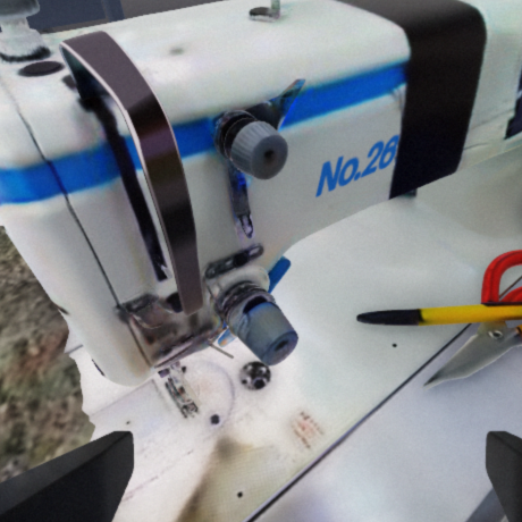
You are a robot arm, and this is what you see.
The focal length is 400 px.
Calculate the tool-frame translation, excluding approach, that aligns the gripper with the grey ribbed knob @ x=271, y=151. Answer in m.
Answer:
You'd move 0.011 m left and 0.078 m up.
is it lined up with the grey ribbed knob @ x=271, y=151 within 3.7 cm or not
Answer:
no
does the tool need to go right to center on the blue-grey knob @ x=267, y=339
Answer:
no
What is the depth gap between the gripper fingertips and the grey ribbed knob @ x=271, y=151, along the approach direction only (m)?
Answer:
It's 0.031 m.
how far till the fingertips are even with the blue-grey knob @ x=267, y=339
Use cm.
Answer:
Close to 6.7 cm.
